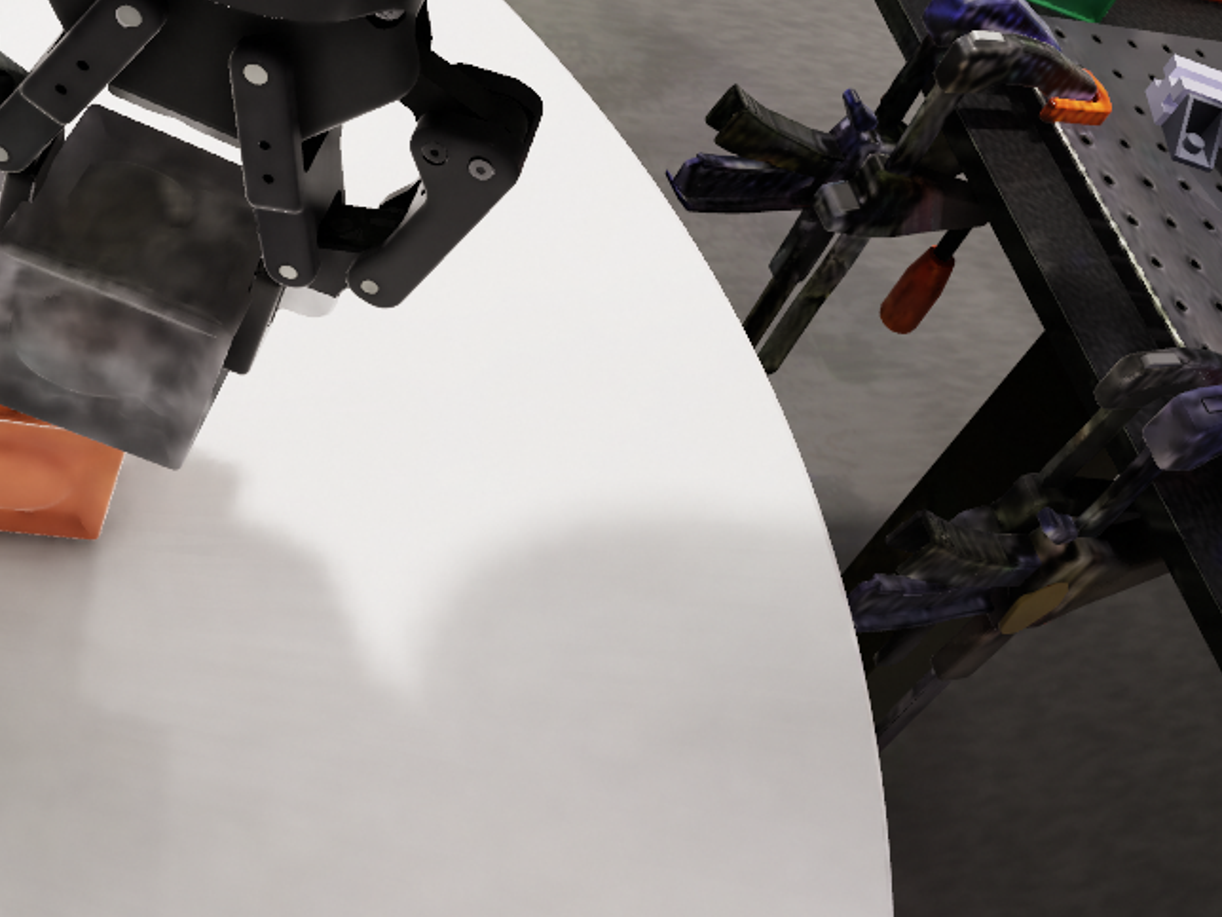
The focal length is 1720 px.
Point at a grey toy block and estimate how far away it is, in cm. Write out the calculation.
Location: (109, 331)
Edge pixels: (65, 428), (176, 137)
Size in the image = √((176 − 65)² + (428 − 137)²) = 311 px
Physical size ≈ 7.6 cm
Depth = focal length × physical size ÷ size in the image = 1720 × 7.6 ÷ 311 = 42.0 cm
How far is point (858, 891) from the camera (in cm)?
53.5
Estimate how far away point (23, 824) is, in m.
0.434
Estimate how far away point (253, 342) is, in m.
0.412
